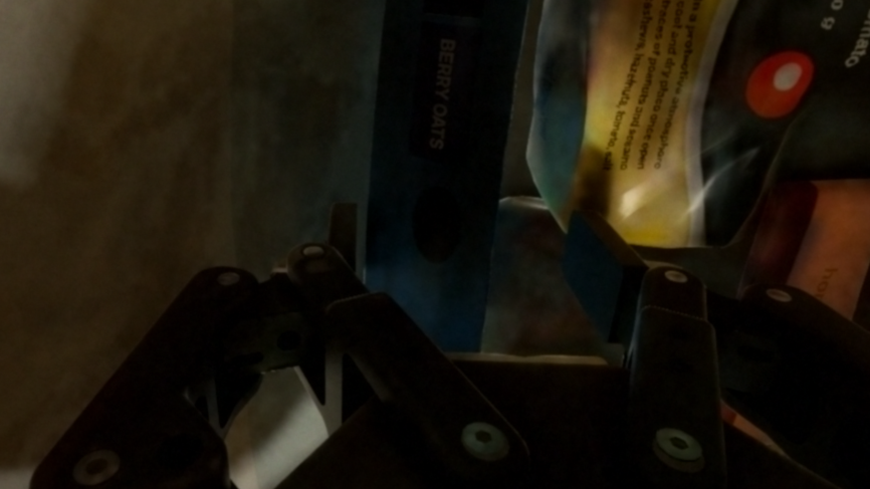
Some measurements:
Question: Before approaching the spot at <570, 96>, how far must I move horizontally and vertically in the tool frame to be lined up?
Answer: 3.5 cm right / 3.6 cm up

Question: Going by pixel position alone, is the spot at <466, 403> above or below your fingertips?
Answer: below

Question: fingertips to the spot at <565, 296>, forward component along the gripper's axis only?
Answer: 6.9 cm

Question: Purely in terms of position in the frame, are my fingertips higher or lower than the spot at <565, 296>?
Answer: higher

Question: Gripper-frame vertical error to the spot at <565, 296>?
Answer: 6.9 cm down

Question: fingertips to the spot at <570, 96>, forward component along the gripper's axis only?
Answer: 1.9 cm

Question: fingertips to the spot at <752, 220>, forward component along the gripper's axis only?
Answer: 0.7 cm

